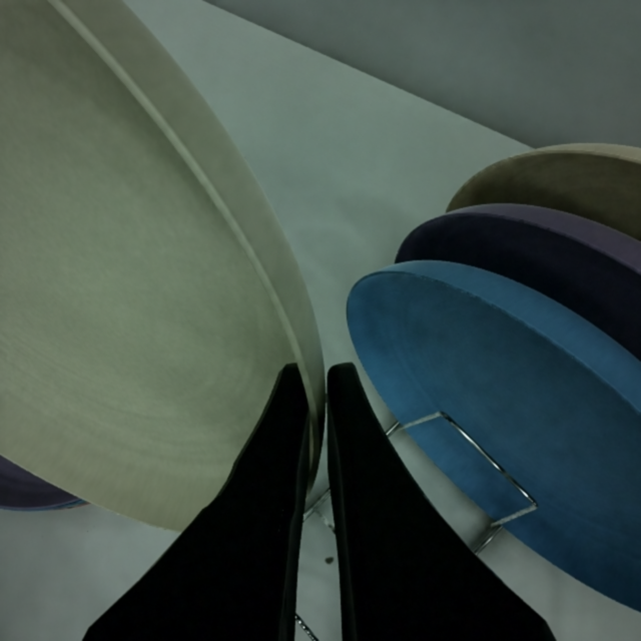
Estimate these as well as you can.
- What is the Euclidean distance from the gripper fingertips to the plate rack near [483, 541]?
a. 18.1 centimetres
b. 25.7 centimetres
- b
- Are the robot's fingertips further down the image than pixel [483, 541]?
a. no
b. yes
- a
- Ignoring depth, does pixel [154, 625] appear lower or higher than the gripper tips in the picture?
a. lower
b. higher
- a
